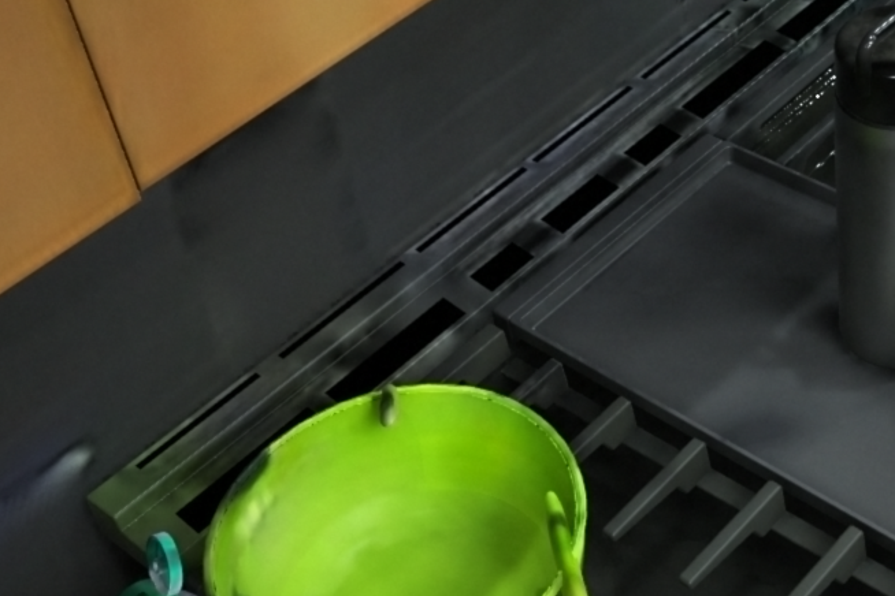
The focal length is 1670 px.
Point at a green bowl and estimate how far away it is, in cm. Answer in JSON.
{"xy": [372, 552], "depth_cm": 94.4}
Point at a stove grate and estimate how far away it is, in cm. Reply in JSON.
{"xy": [831, 550], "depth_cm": 92.0}
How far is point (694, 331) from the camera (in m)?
1.077
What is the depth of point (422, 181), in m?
1.123
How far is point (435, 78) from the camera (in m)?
1.099
